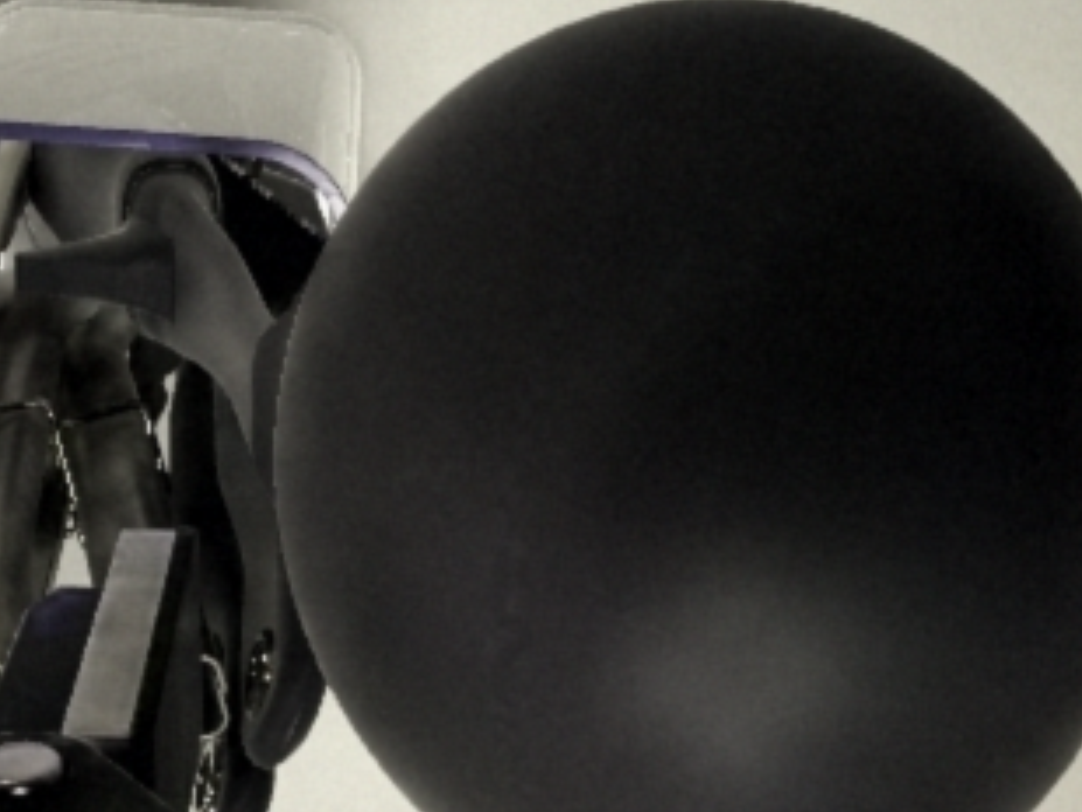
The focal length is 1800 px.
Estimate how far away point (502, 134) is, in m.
0.162
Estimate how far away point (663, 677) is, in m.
0.145
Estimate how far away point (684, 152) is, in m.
0.150
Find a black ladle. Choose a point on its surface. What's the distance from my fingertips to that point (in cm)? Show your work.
Where the fingertips would meet: at (664, 586), depth ≈ 16.8 cm
Black ladle: at (663, 411), depth ≈ 14.3 cm
Forward = object depth − fingertip depth = 14.3 − 16.8 = -2.5 cm
Right of the fingertips ≈ -0.5 cm
Down from the fingertips ≈ -1.6 cm
Total distance = √(forward² + right² + down²) = √((-2.5)² + (-0.5)² + (-1.6)²) = 3.0 cm
